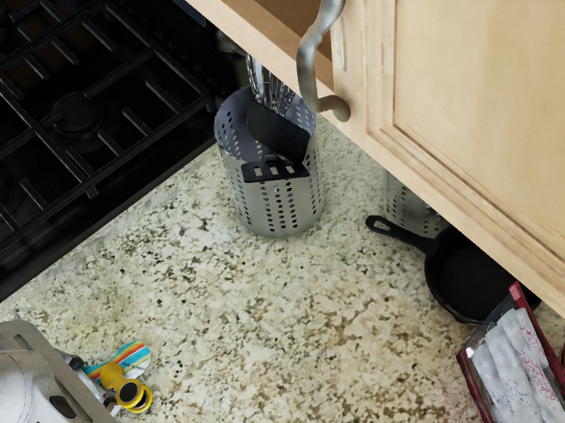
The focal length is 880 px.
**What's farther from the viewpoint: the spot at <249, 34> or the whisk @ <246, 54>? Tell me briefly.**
The whisk @ <246, 54> is the farther one.

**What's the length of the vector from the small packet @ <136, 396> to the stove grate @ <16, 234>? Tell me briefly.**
Roughly 11.3in in a straight line.

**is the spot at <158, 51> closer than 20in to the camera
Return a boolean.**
false

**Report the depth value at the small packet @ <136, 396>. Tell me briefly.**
It's about 39.8in away.

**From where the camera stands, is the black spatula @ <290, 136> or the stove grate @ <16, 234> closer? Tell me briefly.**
Going with the black spatula.

